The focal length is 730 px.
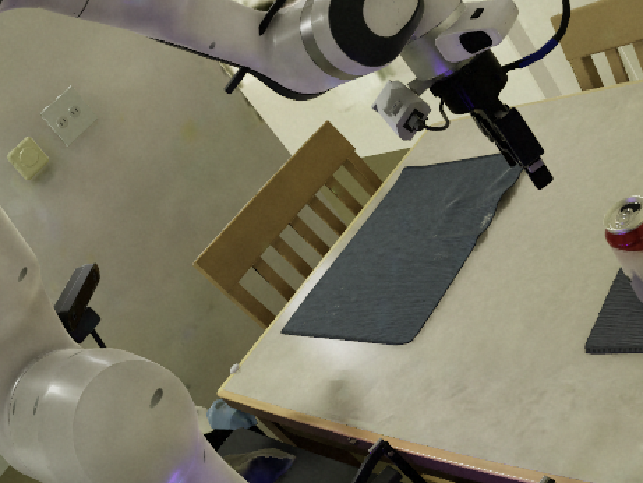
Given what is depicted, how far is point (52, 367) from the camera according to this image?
1.562 ft

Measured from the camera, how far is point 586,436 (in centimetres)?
67.5

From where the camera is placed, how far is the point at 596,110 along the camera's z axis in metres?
1.143

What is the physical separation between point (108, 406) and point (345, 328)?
28.41 inches

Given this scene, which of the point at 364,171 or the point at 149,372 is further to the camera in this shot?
the point at 364,171

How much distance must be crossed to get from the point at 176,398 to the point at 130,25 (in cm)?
30.6

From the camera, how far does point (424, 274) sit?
1101mm

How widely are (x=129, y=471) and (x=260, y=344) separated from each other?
849 mm

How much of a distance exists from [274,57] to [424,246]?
537mm

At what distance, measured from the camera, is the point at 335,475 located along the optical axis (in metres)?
0.922

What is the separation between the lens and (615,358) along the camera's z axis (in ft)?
2.384

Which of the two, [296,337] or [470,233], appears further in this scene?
[296,337]

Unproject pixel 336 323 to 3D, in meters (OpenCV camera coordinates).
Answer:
(0.024, 0.130, 1.157)

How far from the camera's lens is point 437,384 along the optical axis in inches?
35.01

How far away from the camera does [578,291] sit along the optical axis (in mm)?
848

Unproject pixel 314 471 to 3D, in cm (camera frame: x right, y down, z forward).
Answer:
(-1.2, 31.2, 95.6)
